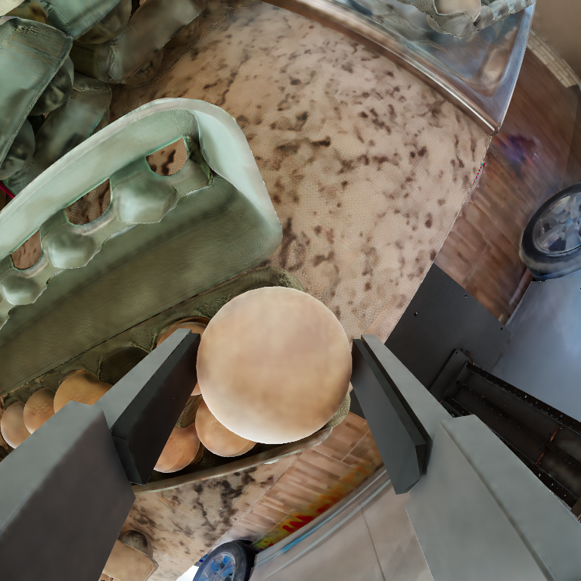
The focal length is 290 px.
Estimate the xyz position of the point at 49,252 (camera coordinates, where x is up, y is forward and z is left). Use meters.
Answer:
(0.019, 0.109, 0.119)

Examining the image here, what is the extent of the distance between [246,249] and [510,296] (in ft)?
5.078

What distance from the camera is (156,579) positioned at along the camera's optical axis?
220 mm

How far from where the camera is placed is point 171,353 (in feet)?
0.206

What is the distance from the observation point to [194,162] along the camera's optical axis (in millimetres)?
111

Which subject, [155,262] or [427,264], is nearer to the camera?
[155,262]

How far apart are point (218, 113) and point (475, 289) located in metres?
1.429

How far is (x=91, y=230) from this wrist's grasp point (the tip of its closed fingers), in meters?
0.106

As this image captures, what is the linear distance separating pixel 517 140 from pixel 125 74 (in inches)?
72.49

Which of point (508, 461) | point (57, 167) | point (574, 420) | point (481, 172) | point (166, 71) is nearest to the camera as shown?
point (508, 461)

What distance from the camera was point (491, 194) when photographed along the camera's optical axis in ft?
3.762

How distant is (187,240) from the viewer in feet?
0.522

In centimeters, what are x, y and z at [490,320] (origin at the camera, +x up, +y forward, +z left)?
(-9.8, 80.0, -65.9)

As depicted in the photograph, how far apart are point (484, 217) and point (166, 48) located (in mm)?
1436

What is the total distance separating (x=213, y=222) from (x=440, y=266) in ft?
4.052

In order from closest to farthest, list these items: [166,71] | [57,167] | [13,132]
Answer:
1. [57,167]
2. [13,132]
3. [166,71]

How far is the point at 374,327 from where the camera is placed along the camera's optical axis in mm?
201

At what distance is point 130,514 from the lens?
0.684 feet

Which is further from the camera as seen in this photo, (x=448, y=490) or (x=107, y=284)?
(x=107, y=284)

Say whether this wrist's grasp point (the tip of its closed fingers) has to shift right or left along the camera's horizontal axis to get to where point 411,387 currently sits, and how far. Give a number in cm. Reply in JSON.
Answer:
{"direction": "right", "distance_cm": 2.8}

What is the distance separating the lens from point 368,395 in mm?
61

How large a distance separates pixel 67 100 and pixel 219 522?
0.364m

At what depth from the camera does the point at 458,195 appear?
0.642 feet

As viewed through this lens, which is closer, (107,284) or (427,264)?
(107,284)

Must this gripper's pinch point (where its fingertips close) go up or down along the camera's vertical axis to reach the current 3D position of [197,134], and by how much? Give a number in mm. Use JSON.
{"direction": "up", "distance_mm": 86}

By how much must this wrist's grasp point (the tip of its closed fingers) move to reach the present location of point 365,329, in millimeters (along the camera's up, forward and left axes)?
(-9, 120, -57)

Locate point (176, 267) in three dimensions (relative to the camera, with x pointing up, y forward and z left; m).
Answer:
(0.013, 0.159, 0.066)
